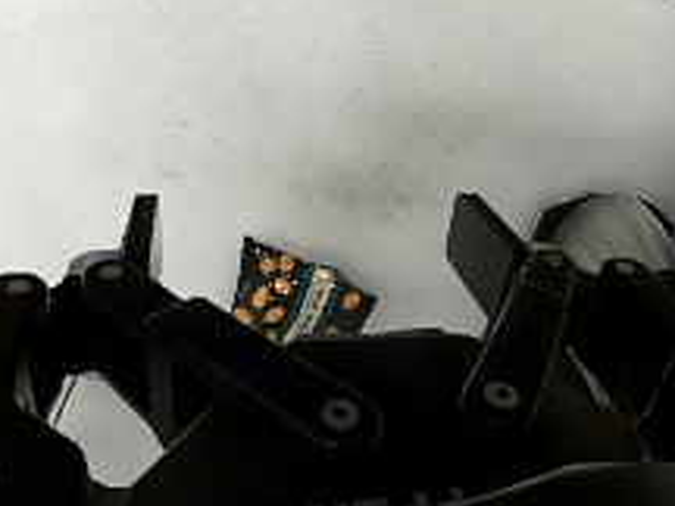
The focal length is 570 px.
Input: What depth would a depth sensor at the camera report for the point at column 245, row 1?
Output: By my estimate, the point at column 245, row 1 is 492 mm from the camera.
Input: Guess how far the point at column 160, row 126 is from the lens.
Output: The z-distance from the camera to the point at column 160, row 126 is 554 mm.
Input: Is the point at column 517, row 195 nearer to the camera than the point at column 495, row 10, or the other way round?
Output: Between the point at column 495, row 10 and the point at column 517, row 195, the one that comes first in depth is the point at column 495, row 10.
